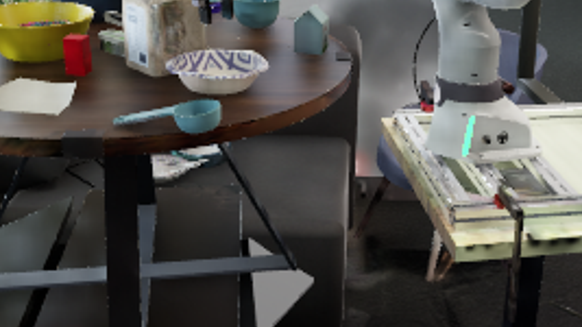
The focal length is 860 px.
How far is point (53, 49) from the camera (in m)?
1.356
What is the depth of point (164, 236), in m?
1.751
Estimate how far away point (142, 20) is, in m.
1.299
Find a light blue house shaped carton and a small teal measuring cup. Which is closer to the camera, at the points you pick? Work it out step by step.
Light blue house shaped carton: at (310, 44), depth: about 148.1 cm
Small teal measuring cup: at (205, 110), depth: about 115.0 cm
Depths: 115.0 < 148.1
Answer: small teal measuring cup
